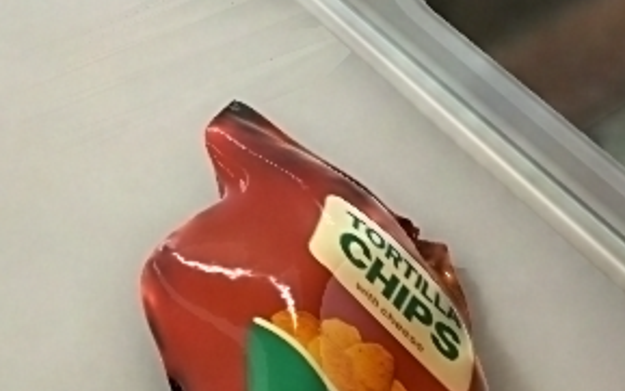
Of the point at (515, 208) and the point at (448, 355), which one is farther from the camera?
point at (515, 208)
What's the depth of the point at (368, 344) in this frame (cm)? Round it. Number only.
39
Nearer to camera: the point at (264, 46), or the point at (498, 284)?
point at (498, 284)
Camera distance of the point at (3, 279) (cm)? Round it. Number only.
47
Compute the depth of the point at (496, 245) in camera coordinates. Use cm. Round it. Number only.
47
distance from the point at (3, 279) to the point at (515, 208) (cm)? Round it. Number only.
17
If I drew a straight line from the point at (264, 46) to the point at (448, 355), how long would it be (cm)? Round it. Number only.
17
